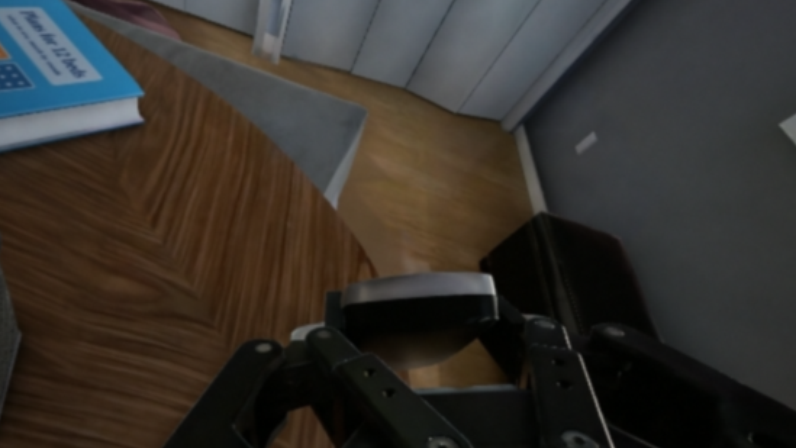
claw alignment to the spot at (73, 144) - Left 26.0 cm and up 6.8 cm
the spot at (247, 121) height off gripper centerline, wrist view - Up 9.3 cm
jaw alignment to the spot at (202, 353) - Left 13.1 cm and down 8.1 cm
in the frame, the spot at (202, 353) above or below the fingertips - Below
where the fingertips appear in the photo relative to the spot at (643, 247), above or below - Below
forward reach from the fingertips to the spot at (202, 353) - 9.3 cm
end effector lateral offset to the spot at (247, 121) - Left 12.9 cm
